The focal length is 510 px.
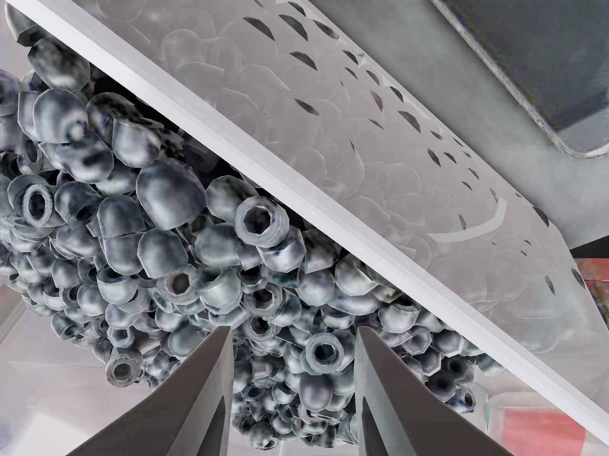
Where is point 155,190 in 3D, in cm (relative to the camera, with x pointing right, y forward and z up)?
(-4.1, 14.2, 1.0)

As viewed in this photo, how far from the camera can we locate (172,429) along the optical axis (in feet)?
0.224

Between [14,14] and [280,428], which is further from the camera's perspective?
[280,428]

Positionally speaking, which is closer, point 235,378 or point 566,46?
point 566,46

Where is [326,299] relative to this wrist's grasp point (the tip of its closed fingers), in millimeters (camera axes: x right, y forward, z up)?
(9, 55, 3)

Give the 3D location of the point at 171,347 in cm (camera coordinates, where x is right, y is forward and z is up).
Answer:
(-5.5, 21.2, -4.9)

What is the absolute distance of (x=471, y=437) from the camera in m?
0.067

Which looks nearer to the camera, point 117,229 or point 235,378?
point 117,229

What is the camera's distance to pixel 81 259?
21.8cm

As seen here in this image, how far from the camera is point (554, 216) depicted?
281 mm

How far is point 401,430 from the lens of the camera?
71mm

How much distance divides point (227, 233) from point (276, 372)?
0.449 ft

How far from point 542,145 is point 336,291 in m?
0.147

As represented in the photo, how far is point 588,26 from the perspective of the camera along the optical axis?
7.96 inches

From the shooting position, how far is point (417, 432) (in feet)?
0.223

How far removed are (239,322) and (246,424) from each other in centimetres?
15.8

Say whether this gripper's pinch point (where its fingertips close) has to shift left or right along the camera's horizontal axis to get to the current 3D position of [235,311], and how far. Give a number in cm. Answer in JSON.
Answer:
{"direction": "left", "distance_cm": 2.3}

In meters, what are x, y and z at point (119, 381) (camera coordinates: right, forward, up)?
(-0.079, 0.219, -0.065)

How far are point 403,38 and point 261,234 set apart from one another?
0.142 m

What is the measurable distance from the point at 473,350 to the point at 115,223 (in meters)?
0.170

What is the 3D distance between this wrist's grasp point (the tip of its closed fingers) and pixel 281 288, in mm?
68

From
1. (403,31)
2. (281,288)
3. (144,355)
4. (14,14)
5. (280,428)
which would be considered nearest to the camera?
(14,14)

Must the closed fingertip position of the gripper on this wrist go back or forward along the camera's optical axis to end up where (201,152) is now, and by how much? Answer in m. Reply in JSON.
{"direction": "forward", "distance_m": 0.037}

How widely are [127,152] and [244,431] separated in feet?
0.743

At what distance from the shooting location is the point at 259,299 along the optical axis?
0.590 ft

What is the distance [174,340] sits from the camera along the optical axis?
211 millimetres

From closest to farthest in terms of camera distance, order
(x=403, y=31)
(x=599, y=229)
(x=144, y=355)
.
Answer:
(x=403, y=31) < (x=144, y=355) < (x=599, y=229)
